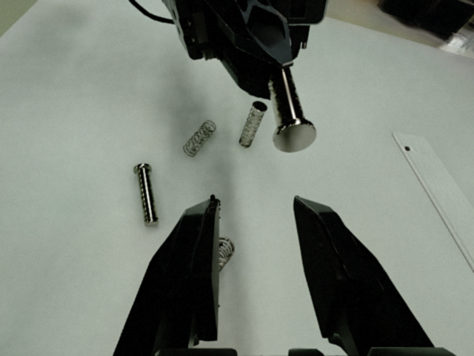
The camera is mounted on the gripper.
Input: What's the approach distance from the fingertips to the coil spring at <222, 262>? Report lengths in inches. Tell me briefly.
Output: About 0.9 inches, forward only.
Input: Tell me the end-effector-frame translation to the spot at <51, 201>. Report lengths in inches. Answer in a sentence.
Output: It's 6.4 inches to the left, 2.0 inches down and 3.0 inches forward.
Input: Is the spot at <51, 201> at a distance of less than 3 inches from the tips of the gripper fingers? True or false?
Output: False.
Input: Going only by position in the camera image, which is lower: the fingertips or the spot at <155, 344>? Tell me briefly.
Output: In the camera image, the spot at <155, 344> appears lower than the fingertips.
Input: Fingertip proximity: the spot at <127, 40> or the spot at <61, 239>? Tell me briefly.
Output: The spot at <61, 239> is nearer.
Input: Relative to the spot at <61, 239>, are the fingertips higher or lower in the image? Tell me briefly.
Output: In the image, the fingertips appear higher than the spot at <61, 239>.
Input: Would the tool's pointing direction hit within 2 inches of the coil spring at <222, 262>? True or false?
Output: False.
